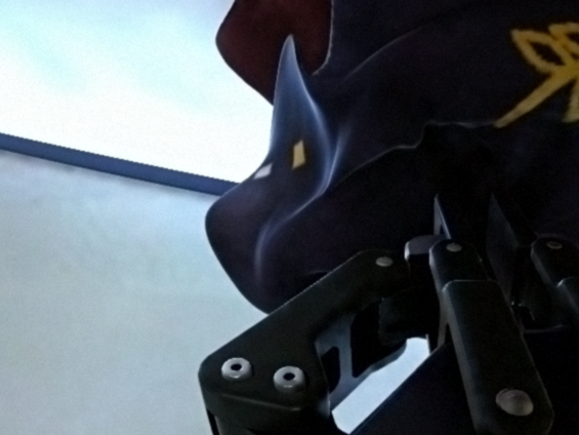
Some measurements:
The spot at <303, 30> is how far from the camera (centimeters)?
Around 22 centimeters.
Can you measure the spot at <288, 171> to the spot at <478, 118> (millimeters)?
I get 83 millimeters.
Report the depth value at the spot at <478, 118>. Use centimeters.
Depth: 14 centimeters.
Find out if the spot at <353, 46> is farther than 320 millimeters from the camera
no
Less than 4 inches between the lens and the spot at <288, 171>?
no
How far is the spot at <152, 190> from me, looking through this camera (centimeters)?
Maybe 44 centimeters.
